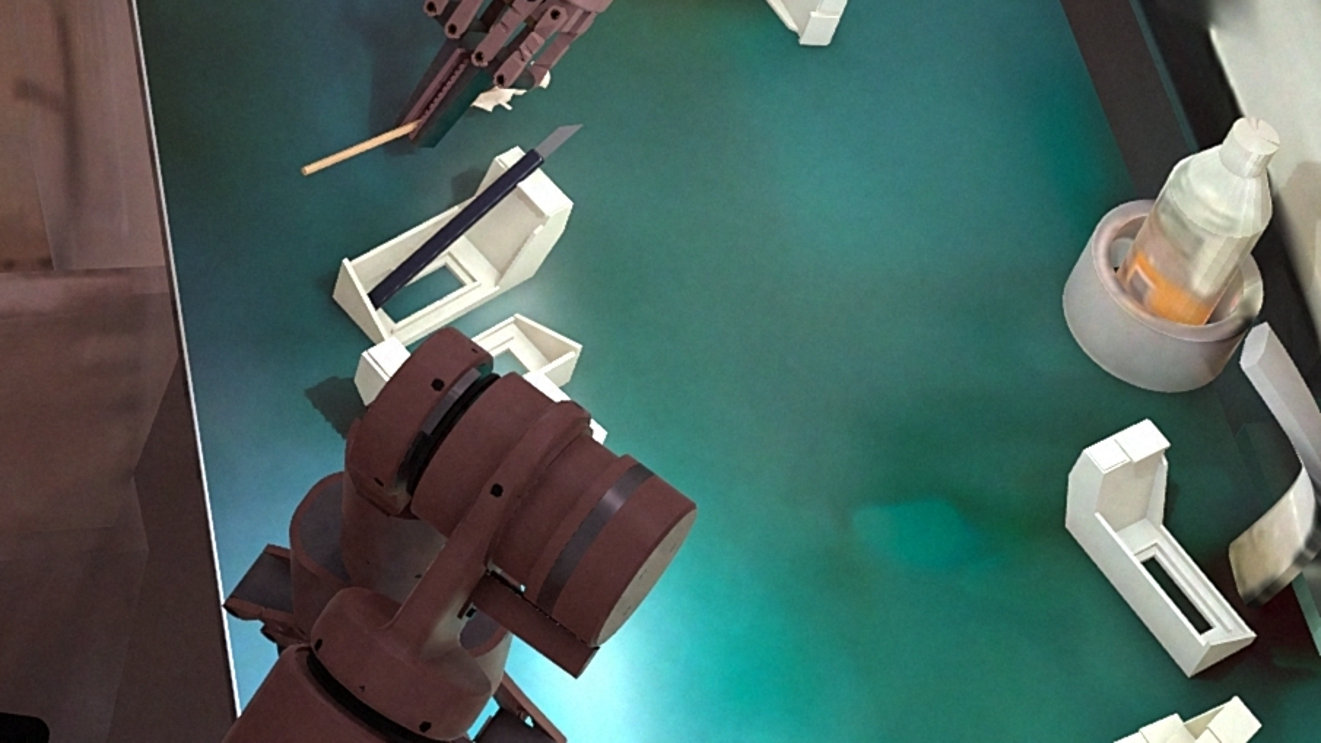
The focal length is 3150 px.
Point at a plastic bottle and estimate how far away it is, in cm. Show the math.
Pixel: (1185, 250)
Edge pixels: (1151, 208), (1243, 261)
Size in the image = √((1243 − 1151)² + (261 − 208)²) = 106 px
True size ≈ 5.7 cm
Distance = focal length × true size ÷ size in the image = 3150 × 5.7 ÷ 106 = 169.4 cm
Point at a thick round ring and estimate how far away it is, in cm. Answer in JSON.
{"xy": [1158, 352], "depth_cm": 172.6}
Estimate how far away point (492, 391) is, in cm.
99.3
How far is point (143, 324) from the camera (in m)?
1.849
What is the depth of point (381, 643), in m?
0.987
